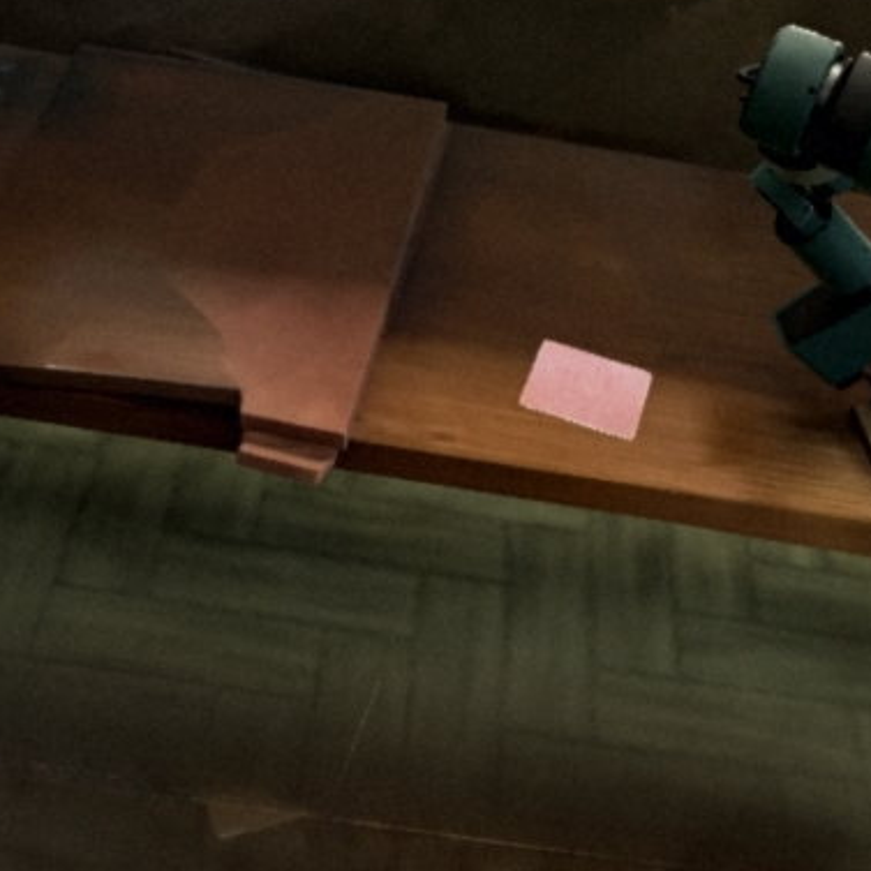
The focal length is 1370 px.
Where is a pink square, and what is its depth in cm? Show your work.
Pixel: (578, 373)
Edge pixels: (531, 371), (642, 407)
Size in pixels = sqrt((642 - 531)^2 + (407 - 371)^2) = 117 px
Physical size ≈ 9.7 cm
Depth = focal length * physical size / size in pixels = 1370 * 9.7 / 117 = 113.6 cm
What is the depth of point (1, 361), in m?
1.03
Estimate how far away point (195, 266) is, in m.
1.15
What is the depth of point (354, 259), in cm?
117.9
